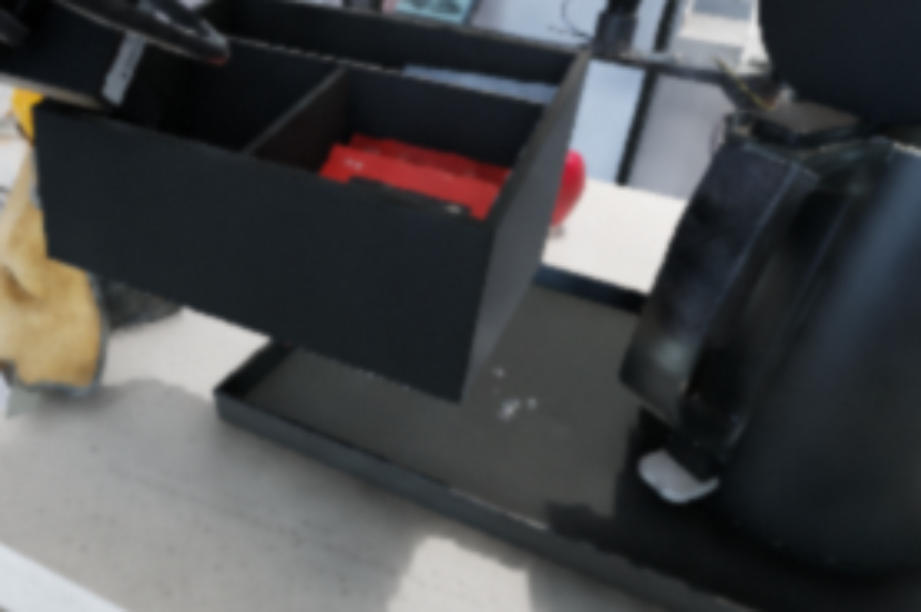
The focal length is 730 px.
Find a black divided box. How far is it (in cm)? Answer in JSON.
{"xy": [211, 234], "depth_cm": 22.8}
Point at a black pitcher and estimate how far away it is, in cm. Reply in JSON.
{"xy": [896, 221], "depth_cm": 25.2}
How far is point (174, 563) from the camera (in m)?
0.281
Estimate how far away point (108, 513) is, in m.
0.299
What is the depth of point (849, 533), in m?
0.294
